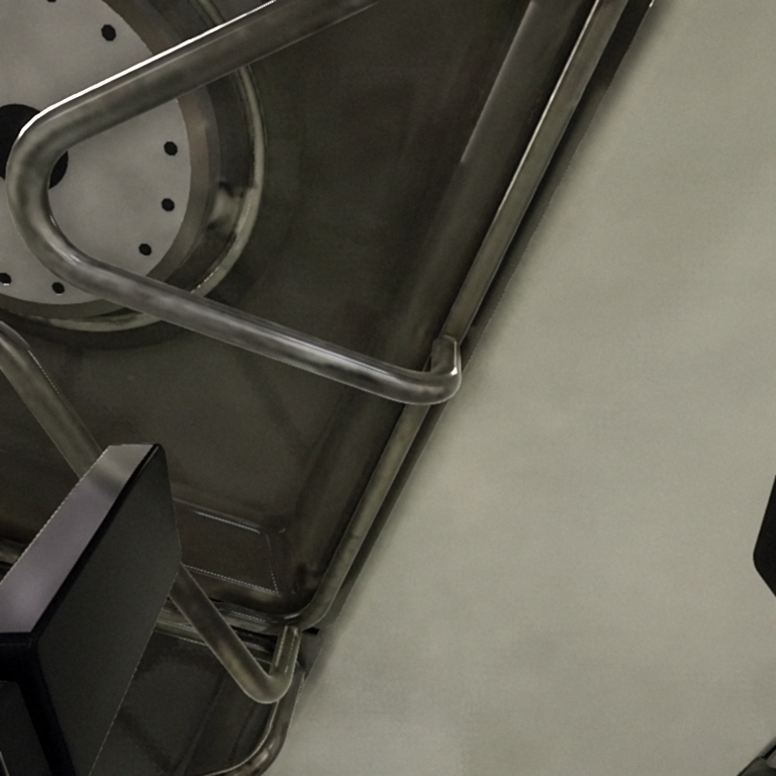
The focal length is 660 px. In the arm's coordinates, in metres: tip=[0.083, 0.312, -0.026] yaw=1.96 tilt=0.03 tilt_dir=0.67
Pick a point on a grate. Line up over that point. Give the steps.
Grate: at (147, 90)
Going straight down, the gripper lands at: (431, 315)
Gap right in the picture: about -0.051 m
Gap up in the picture: about 0.053 m
Picture right, in the arm's axes = (cos(yaw), sin(yaw)) = (cos(1.96), sin(1.96)) = (-0.379, 0.925)
Picture up, in the arm's axes = (-sin(yaw), cos(yaw)) = (-0.925, -0.379)
Move = gap right * picture right + gap up * picture up = -0.051 * (-0.379, 0.925) + 0.053 * (-0.925, -0.379) = (-0.030, -0.067) m
Target = tip + move = (0.083, 0.312) + (-0.030, -0.067) = (0.053, 0.245) m
Length of the move = sqrt((-0.030)^2 + (-0.067)^2) = 0.073 m
Lined up before moving (within 0.02 m)? 0.073 >= 0.02, so no
